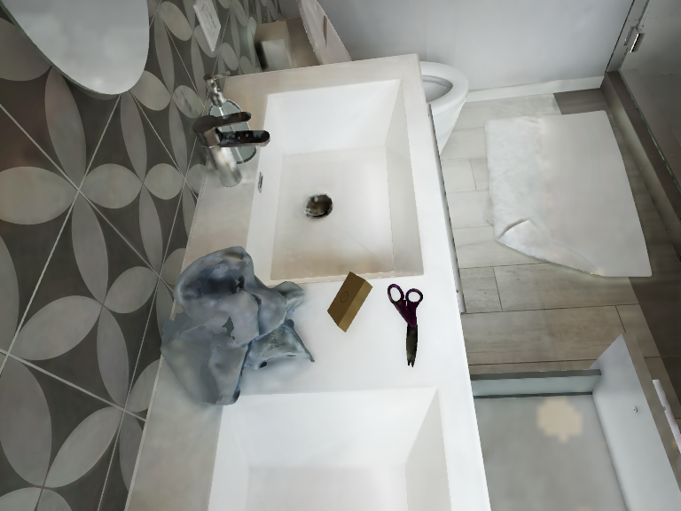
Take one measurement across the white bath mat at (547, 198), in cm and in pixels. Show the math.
Actual size ≈ 58.0 cm
Opposite edges: (487, 203), (632, 192)
Size in pixels = √((632 − 487)² + (203 − 192)²) = 145 px
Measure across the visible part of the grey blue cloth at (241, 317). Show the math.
Actual size ≈ 24.5 cm
Opposite edges: (164, 357), (300, 287)
Size in pixels = √((300 − 164)² + (357 − 287)²) = 153 px
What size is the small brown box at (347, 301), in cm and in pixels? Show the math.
Actual size ≈ 8.3 cm
Opposite edges: (335, 322), (362, 277)
Size in pixels = √((362 − 335)² + (322 − 277)²) = 52 px
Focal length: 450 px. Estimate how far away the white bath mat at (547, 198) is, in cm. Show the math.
Depth = focal length × actual size / size in pixels = 450 × 58.0 / 145 = 180.0 cm
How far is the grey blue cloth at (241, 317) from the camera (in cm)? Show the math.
Depth = focal length × actual size / size in pixels = 450 × 24.5 / 153 = 72.1 cm
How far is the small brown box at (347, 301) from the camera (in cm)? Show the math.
Depth = focal length × actual size / size in pixels = 450 × 8.3 / 52 = 71.8 cm
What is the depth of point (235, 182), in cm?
95.0
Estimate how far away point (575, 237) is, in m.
1.765
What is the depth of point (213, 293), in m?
0.710
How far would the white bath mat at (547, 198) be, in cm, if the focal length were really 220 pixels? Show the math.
Depth = focal length × actual size / size in pixels = 220 × 58.0 / 145 = 88.0 cm
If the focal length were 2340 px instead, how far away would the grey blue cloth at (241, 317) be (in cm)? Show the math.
Depth = focal length × actual size / size in pixels = 2340 × 24.5 / 153 = 374.7 cm
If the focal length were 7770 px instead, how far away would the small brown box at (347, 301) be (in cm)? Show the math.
Depth = focal length × actual size / size in pixels = 7770 × 8.3 / 52 = 1240.2 cm
